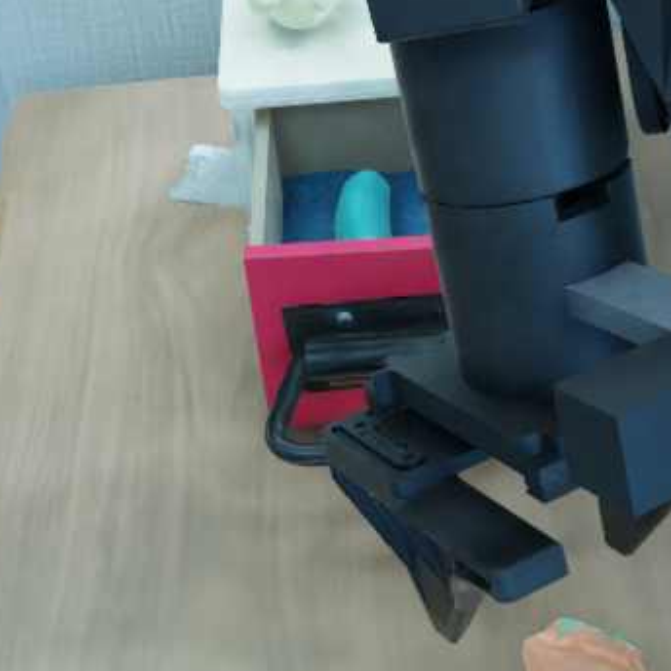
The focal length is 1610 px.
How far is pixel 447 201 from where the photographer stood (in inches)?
16.45

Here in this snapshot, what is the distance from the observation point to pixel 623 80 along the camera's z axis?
0.848 metres

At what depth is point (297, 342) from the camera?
2.093 ft

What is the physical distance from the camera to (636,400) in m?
0.348

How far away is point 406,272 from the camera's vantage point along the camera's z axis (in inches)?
24.31

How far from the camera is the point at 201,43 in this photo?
3.033 feet

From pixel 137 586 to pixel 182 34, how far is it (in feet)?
1.343

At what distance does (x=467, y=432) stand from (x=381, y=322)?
198 mm

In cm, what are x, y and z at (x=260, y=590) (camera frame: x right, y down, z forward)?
(-2.8, 9.6, 60.4)

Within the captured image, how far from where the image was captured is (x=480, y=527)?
1.388ft

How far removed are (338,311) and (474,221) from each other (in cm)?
21.7

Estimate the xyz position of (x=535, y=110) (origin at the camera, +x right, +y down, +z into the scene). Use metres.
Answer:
(0.049, -0.056, 0.398)

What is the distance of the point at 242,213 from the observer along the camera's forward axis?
0.788m

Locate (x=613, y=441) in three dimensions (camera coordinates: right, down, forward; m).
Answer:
(0.060, 0.023, 0.348)

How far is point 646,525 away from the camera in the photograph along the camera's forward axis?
20.34 inches
